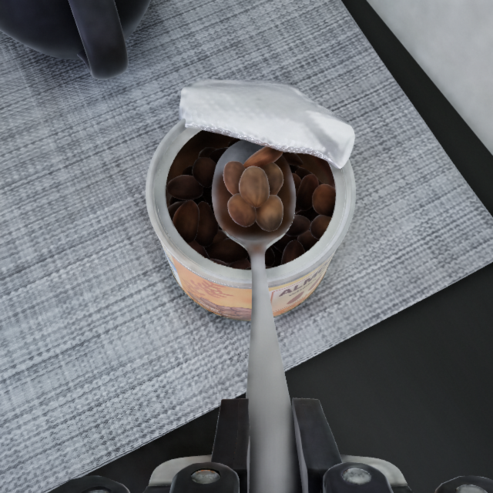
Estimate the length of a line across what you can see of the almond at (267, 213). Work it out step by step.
True size ≈ 1.1 cm
Edges: (256, 214), (283, 212)
Size in the image = sqrt((283 - 256)^2 + (214 - 212)^2) = 27 px
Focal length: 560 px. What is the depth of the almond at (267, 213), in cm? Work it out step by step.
Distance = focal length * true size / size in the image = 560 * 1.1 / 27 = 22.8 cm
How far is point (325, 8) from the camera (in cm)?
33.7
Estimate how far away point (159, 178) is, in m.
0.23
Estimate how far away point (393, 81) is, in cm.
31.9
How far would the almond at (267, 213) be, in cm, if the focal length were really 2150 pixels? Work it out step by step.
Distance = focal length * true size / size in the image = 2150 * 1.1 / 27 = 87.6 cm
